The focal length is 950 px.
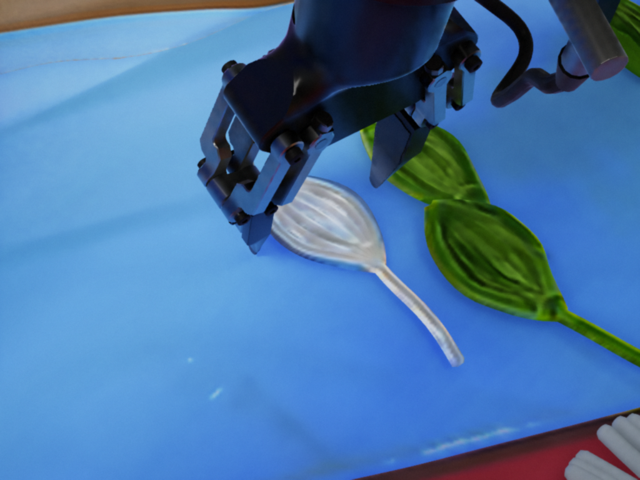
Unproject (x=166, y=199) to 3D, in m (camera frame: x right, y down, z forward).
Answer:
(-0.073, -0.019, 0.451)

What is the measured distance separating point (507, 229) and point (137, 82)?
0.738ft

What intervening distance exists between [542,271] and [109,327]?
7.19 inches

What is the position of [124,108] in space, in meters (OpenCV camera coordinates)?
(-0.103, -0.070, 0.501)

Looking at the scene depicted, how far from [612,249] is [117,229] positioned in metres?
0.224

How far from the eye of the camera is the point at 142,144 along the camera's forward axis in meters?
0.480

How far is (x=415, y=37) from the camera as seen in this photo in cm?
28.2

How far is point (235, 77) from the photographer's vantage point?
314 millimetres

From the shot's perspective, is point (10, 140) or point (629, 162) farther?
point (10, 140)

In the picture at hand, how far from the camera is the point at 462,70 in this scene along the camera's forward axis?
0.342 meters

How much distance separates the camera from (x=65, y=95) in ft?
1.663

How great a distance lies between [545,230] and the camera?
0.421m

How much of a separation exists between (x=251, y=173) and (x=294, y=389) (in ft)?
0.285

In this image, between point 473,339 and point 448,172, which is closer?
point 473,339

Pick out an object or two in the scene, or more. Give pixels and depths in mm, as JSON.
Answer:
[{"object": "white petal", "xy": [325, 222], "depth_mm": 425}, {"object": "green leaf", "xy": [514, 259], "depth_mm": 396}]

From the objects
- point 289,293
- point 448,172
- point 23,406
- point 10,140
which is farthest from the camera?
point 10,140

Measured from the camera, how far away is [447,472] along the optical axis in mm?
337

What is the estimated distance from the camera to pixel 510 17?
33.1cm
